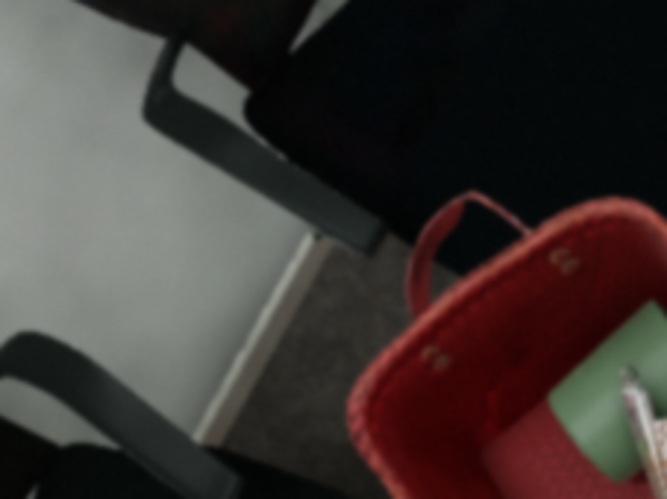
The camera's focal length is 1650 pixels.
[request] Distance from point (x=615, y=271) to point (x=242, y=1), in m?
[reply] 0.65
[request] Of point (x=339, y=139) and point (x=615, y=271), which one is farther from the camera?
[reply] point (x=339, y=139)
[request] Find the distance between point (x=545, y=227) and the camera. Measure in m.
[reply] 1.10
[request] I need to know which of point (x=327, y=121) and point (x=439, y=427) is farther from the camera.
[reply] point (x=327, y=121)
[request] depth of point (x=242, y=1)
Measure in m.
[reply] 1.67
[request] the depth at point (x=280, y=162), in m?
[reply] 1.53
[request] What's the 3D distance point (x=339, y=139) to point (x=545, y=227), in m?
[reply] 0.65
